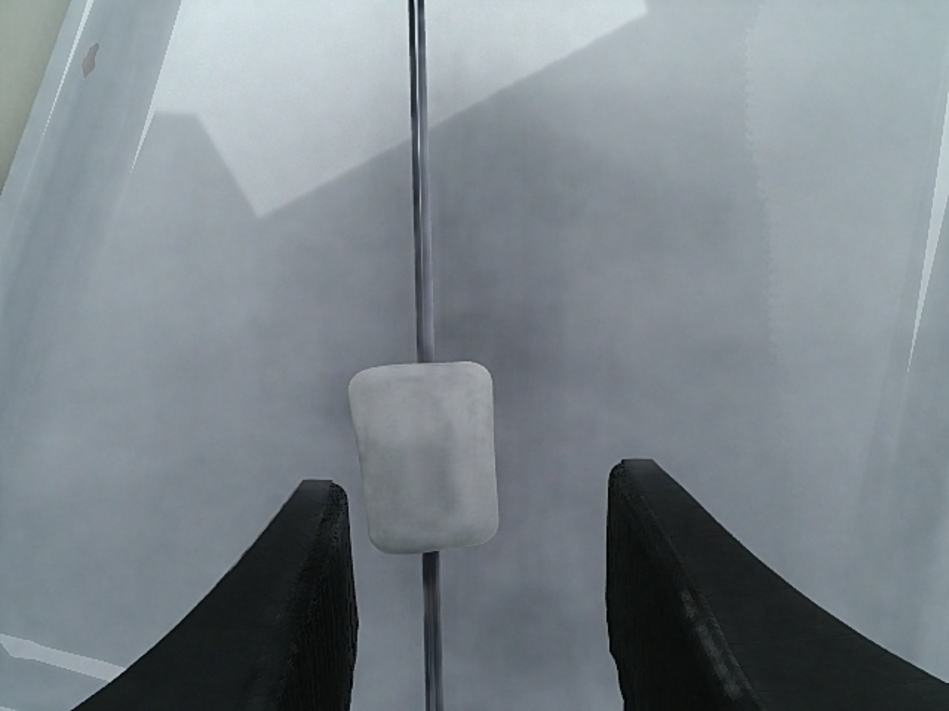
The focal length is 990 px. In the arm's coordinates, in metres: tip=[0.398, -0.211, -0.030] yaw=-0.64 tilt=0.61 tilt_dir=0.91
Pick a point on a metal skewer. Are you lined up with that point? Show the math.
Metal skewer: pixel (418, 11)
Going straight down, the gripper lands at: (475, 533)
Error right in the picture ≈ -0.006 m
Error up in the picture ≈ 0.077 m
Picture right, in the arm's axes = (cos(yaw), sin(yaw)) = (cos(-0.64), sin(-0.64)) = (0.802, -0.597)
Picture up, in the arm's axes = (-sin(yaw), cos(yaw)) = (0.597, 0.802)
Move = error right × picture right + error up × picture up = -0.006 × (0.802, -0.597) + 0.077 × (0.597, 0.802) = (0.041, 0.065) m
Target = tip + move = (0.398, -0.211) + (0.041, 0.065) = (0.439, -0.146) m
Distance to move = √(0.041² + 0.065²) = 0.077 m
Lined up (within 0.02 m)? 0.077 ≥ 0.02, so no
